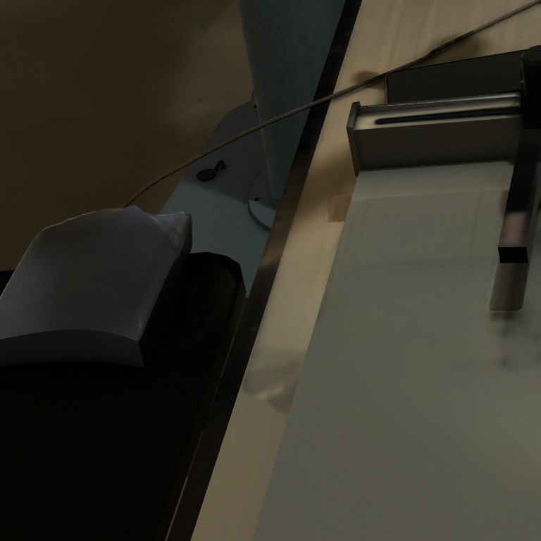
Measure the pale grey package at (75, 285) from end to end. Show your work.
Actual span ≈ 16.2 cm
Endpoints: (6, 284), (181, 287)
Span in the image = sqrt((181 - 6)^2 + (287 - 284)^2) = 175 px
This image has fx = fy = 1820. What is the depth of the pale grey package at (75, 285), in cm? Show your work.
Distance from the camera = focal length * actual span / span in the image = 1820 * 16.2 / 175 = 168.5 cm
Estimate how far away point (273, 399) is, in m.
1.547
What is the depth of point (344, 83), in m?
1.967
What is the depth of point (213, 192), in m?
2.558
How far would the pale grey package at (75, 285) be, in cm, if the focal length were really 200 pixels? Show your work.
Distance from the camera = focal length * actual span / span in the image = 200 * 16.2 / 175 = 18.5 cm
